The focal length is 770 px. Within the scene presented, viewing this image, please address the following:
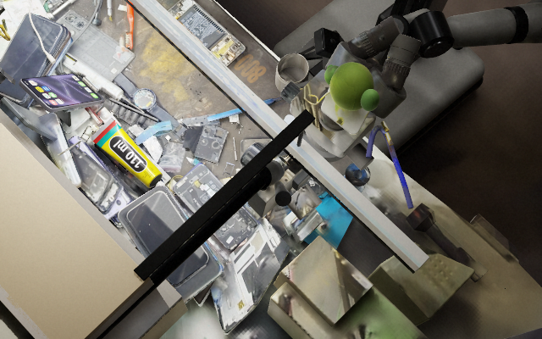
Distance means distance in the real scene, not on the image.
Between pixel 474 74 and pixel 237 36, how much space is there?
105.7 cm

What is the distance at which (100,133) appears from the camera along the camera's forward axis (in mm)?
1368

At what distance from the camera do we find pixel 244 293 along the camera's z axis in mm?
1281

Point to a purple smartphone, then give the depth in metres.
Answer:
(63, 91), 1.298 metres

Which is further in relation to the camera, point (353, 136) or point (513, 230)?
point (513, 230)

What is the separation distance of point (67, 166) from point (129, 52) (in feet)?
0.853

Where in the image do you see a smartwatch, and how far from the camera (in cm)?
(144, 95), 140.4 cm

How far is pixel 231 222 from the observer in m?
1.322

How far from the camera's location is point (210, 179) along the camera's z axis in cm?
134.6

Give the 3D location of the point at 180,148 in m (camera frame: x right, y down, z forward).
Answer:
(-0.162, -0.037, 1.382)

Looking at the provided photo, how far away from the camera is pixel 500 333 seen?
1309 millimetres

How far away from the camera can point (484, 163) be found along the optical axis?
238.9 centimetres

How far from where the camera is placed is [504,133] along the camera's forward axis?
2.422 meters

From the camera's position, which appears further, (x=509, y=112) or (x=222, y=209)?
(x=509, y=112)

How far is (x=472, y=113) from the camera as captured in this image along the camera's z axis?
8.001ft

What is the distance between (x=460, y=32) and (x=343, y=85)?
36.8 cm

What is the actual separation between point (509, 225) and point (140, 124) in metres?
1.367

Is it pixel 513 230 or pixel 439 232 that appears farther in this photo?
pixel 513 230

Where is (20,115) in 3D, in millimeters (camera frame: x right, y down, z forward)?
(-400, -86, 1234)
